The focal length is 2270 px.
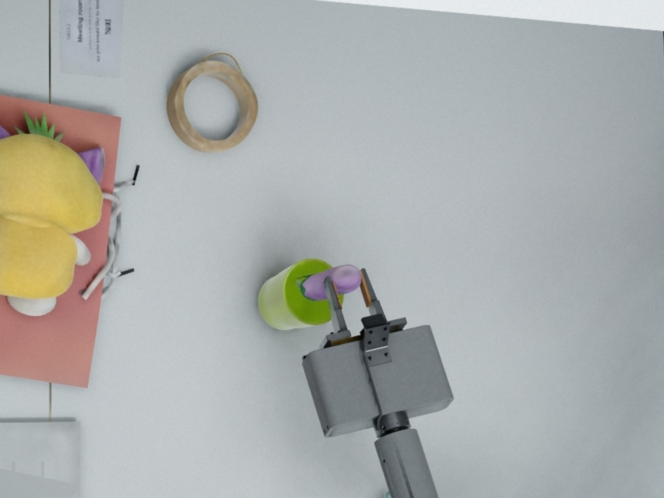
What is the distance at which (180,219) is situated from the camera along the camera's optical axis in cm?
251.6

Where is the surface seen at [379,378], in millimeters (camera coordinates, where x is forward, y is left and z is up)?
(2340, -49, -133)

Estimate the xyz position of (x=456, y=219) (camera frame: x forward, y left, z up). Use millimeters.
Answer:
(2657, -146, 35)

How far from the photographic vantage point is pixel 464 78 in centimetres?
268.9

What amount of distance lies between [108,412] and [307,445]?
23.6 cm

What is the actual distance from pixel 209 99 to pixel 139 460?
41.4cm

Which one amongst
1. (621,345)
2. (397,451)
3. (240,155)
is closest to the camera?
(397,451)

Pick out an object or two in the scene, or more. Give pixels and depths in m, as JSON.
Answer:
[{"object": "tan ring", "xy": [179, 115], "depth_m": 2.505}, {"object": "yellow plush toy", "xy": [36, 229], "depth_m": 2.339}, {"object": "purple toy eggplant", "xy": [346, 282], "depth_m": 2.382}]

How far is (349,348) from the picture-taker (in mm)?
2345

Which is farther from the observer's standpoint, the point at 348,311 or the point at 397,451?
the point at 348,311

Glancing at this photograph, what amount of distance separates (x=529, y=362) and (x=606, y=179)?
0.25 metres

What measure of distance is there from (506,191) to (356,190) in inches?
7.71

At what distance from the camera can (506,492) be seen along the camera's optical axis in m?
2.63

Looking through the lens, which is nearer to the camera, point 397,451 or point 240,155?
point 397,451

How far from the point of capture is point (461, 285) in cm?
264.7

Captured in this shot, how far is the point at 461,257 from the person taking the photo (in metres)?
2.65

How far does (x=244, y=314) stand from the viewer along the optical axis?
99.63 inches

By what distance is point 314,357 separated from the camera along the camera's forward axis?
2.34 m
